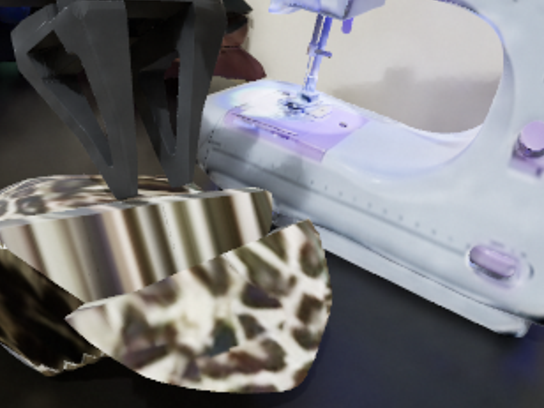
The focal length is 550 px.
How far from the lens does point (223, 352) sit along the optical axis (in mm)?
211

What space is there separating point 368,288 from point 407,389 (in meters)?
0.084

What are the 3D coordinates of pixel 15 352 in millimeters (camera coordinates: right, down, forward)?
(-112, 65, 231)

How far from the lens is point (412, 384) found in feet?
0.975

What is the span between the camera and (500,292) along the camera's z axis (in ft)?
1.103

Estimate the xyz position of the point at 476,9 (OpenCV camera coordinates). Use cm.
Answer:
(10.6, -10.3, 30.3)

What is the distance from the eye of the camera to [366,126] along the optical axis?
0.418 meters

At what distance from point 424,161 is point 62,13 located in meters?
0.243

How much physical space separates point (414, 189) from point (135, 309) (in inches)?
8.42

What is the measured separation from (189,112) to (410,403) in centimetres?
18.0

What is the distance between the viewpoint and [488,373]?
319mm

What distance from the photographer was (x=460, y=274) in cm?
34.5

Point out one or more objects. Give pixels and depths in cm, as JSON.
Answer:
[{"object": "leopard print fabric", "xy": [161, 256], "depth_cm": 23.6}]

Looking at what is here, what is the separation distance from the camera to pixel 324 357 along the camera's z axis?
0.981ft

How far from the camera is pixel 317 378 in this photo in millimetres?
284
